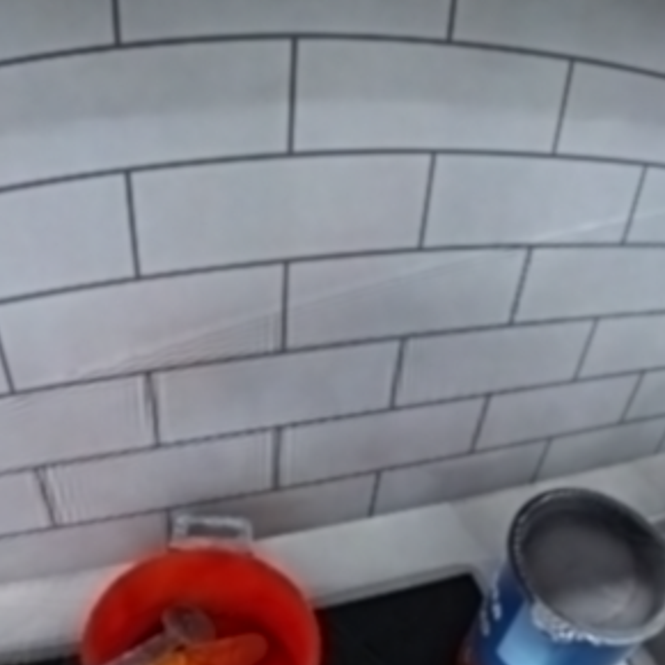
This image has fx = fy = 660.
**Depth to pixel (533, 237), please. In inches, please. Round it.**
Approximately 10 in.

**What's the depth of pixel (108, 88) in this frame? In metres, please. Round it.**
Somewhere near 0.17 m.

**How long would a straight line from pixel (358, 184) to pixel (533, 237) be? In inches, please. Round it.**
3 in or so.

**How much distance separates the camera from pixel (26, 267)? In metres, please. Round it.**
Looks like 0.19 m.

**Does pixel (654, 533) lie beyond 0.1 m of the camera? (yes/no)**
yes

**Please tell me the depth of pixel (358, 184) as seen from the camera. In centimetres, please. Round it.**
Close to 22 cm.

